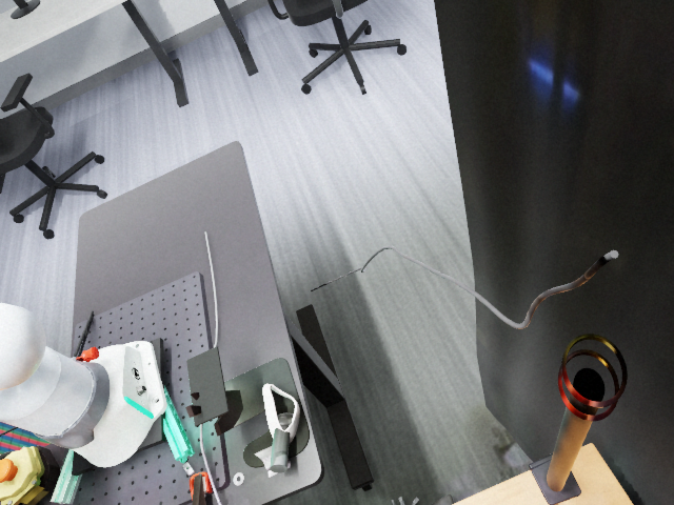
Input: Which has more distance from the camera: the spot at (235, 257) or the spot at (552, 162)?
Options: the spot at (552, 162) | the spot at (235, 257)
Output: the spot at (235, 257)
Input: the spot at (290, 450) vs the spot at (498, 428), which is further away
Options: the spot at (498, 428) | the spot at (290, 450)
Output: the spot at (498, 428)
Input: Would you say the spot at (447, 189) or the spot at (507, 260) is farther from the camera?
Options: the spot at (507, 260) | the spot at (447, 189)
Output: the spot at (447, 189)
Input: Say how far the spot at (552, 162) is from the spot at (498, 428).
Options: 2977 millimetres | 1927 millimetres | 1247 millimetres | 807 millimetres
Output: 1247 millimetres
Input: How far does the spot at (634, 389) lie from the point of view of this shot?
Options: 1132 millimetres | 547 millimetres
Output: 547 millimetres
Input: Please compute the straight-line distance between the spot at (634, 389) and the spot at (235, 257).
Options: 772 millimetres | 405 millimetres
Output: 772 millimetres
